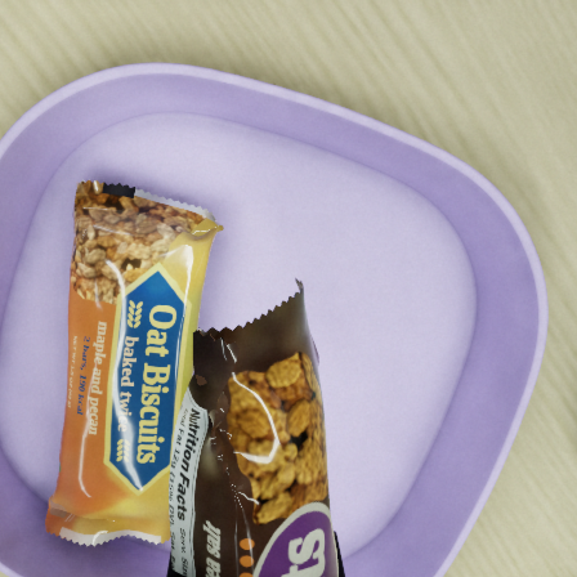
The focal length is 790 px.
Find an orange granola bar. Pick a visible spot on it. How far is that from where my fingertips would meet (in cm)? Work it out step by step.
Where the fingertips would meet: at (255, 570), depth ≈ 17.7 cm
Orange granola bar: at (135, 383), depth ≈ 24.6 cm
Forward = object depth − fingertip depth = 24.6 − 17.7 = 6.9 cm
Right of the fingertips ≈ -3.7 cm
Down from the fingertips ≈ -3.6 cm
Total distance = √(forward² + right² + down²) = √(6.9² + (-3.7)² + (-3.6)²) = 8.6 cm
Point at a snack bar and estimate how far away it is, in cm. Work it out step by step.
Position in the image: (242, 528)
Edges: (171, 460), (327, 446)
Span in pixels = √((327 − 171)² + (460 − 446)²) = 157 px
Real span ≈ 2.9 cm
Distance from the camera = focal length × real span ÷ span in pixels = 790 × 2.9 ÷ 157 = 14.6 cm
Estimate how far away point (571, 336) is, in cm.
27.3
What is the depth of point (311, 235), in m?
0.26
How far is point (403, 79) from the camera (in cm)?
25.0
